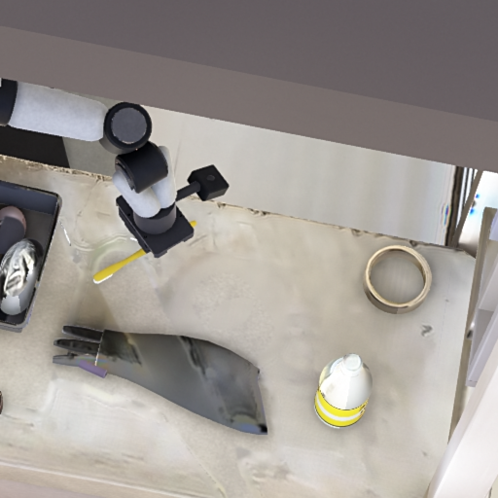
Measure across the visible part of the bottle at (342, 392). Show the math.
Actual span ≈ 6.9 cm
Edge pixels: (318, 386), (368, 399)
Span in the image = sqrt((368 - 318)^2 + (399 - 386)^2) = 52 px
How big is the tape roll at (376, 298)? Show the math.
Actual span ≈ 9.8 cm
Edge pixels: (386, 312), (407, 247)
Span in the image = sqrt((407 - 386)^2 + (312 - 247)^2) = 68 px
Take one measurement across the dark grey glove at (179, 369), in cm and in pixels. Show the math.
Actual span ≈ 29.2 cm
Edge pixels: (63, 327), (262, 400)
Span in the image = sqrt((262 - 63)^2 + (400 - 327)^2) = 212 px
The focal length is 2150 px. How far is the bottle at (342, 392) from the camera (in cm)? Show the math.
Depth = focal length * actual span / span in the image = 2150 * 6.9 / 52 = 285.3 cm
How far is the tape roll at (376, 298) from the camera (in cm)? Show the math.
Depth = focal length * actual span / span in the image = 2150 * 9.8 / 68 = 309.9 cm
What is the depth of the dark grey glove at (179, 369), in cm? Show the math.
Depth = focal length * actual span / span in the image = 2150 * 29.2 / 212 = 296.1 cm
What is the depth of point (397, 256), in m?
3.04
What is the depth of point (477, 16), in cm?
113.6
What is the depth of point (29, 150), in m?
3.46
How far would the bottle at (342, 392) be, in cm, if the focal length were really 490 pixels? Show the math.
Depth = focal length * actual span / span in the image = 490 * 6.9 / 52 = 65.0 cm
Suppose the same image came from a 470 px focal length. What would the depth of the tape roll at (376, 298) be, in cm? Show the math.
Depth = focal length * actual span / span in the image = 470 * 9.8 / 68 = 67.7 cm
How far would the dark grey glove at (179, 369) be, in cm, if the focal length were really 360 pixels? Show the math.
Depth = focal length * actual span / span in the image = 360 * 29.2 / 212 = 49.6 cm
